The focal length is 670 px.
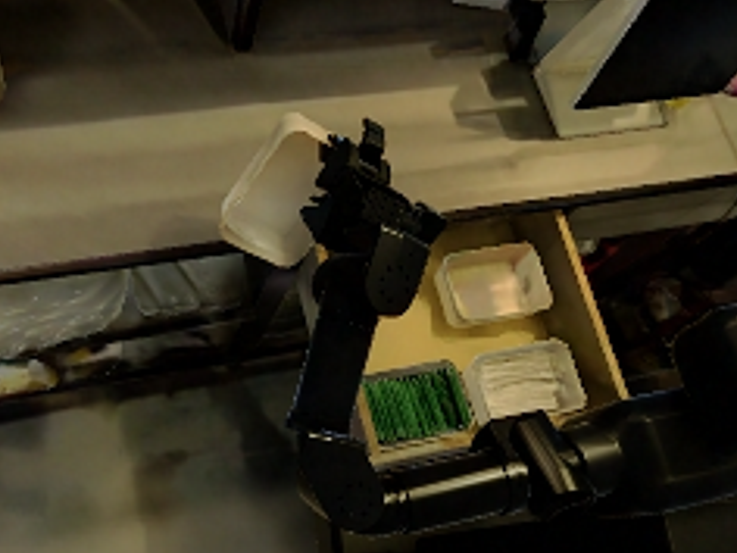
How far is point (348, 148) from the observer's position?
93.1 centimetres

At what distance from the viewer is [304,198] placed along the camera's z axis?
1167 millimetres

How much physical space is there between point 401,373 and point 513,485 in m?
0.532

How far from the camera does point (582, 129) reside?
1.599 metres

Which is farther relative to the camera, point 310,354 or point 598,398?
point 598,398

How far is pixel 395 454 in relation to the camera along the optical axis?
3.972ft

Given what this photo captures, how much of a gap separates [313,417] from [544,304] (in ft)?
2.892

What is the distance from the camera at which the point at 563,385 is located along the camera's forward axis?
1524mm

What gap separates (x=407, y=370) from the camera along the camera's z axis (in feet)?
4.562

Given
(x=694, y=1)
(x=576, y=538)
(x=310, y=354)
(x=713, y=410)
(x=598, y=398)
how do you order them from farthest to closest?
(x=598, y=398)
(x=694, y=1)
(x=576, y=538)
(x=713, y=410)
(x=310, y=354)

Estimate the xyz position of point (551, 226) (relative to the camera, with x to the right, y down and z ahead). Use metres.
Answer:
(0.369, -0.091, 1.567)

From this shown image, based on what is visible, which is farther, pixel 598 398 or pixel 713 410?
pixel 598 398

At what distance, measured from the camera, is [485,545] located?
53.17 inches

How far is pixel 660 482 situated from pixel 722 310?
0.225 m

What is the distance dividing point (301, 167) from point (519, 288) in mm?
695

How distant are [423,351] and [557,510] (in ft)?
2.026

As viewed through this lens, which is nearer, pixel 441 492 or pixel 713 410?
pixel 441 492

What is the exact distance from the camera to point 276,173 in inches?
44.27

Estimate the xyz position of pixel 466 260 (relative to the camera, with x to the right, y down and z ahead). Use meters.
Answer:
(0.203, -0.024, 1.569)

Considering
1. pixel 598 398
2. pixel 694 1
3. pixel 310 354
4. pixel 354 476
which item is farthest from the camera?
pixel 598 398

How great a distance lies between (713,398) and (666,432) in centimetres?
7.8

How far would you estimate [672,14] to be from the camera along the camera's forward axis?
136.0 centimetres

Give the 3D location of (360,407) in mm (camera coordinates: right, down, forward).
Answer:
(-15, 241, 1229)
